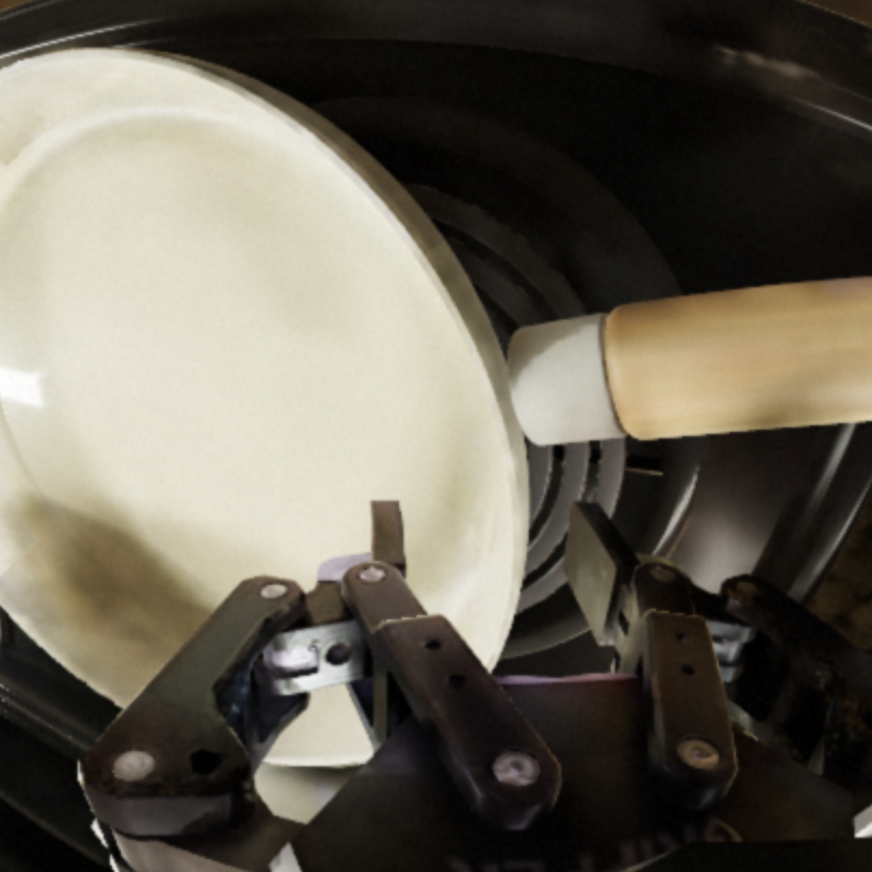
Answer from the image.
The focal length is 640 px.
How far away from the viewer does point column 473, row 162 sit? Roughly is fine.
16 cm.
what is distance of the pan near column 139, row 378 to the camera
Roughly is fine.
23 cm.
What translation, sideways and vertical only, points the jaws at the pan near column 139, row 378? Roughly is fine.
Left by 12 cm / up by 3 cm.
Tool tip moves 6 cm along its heading. Still short of point column 44, row 510 afterwards?
Yes.
How far should the hand move laterally to line up with point column 44, row 510? Roughly is fine.
Left by 20 cm.
